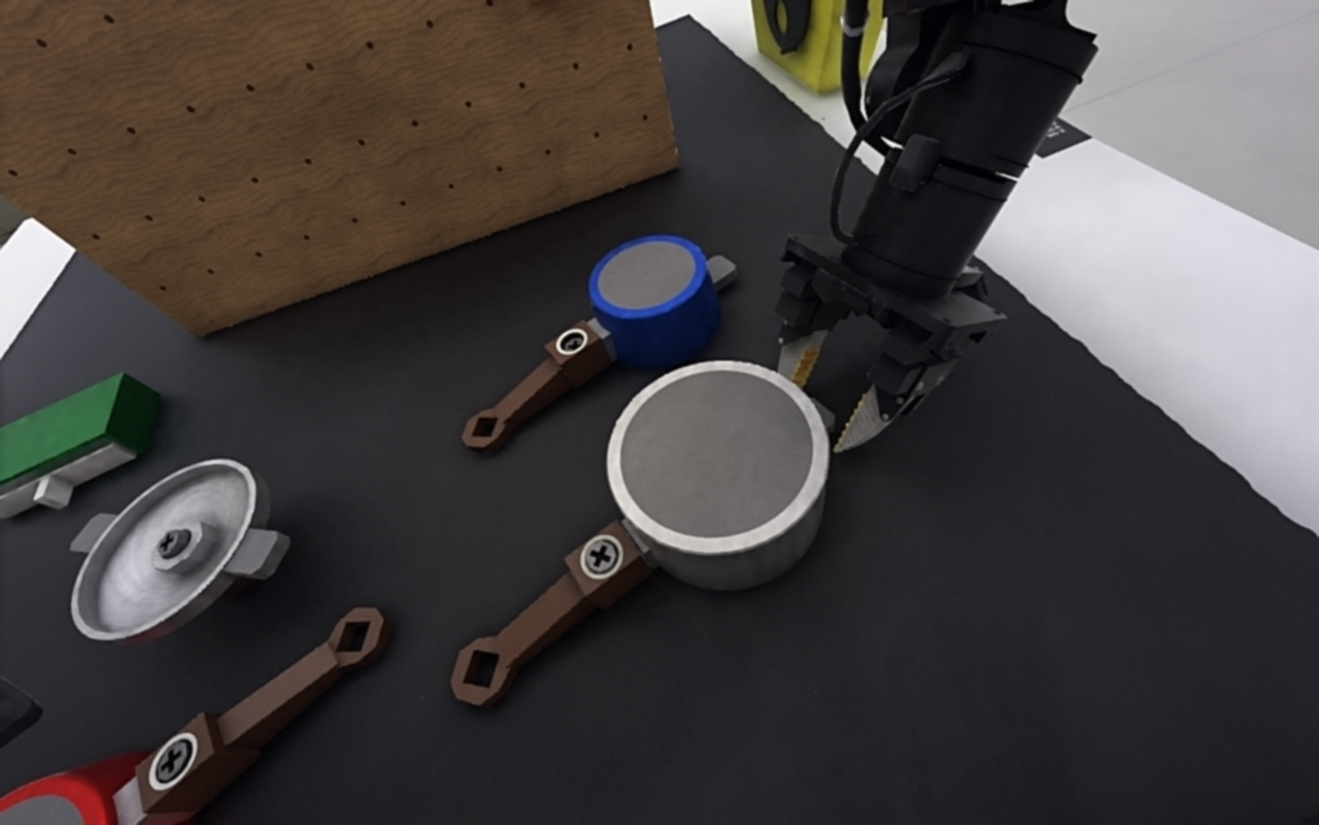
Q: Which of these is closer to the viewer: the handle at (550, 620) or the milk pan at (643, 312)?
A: The handle
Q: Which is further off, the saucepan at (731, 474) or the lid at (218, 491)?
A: The lid
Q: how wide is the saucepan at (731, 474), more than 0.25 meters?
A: No
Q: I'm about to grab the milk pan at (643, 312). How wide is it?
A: 0.105 meters
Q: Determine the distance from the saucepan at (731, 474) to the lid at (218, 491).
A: 0.354 meters
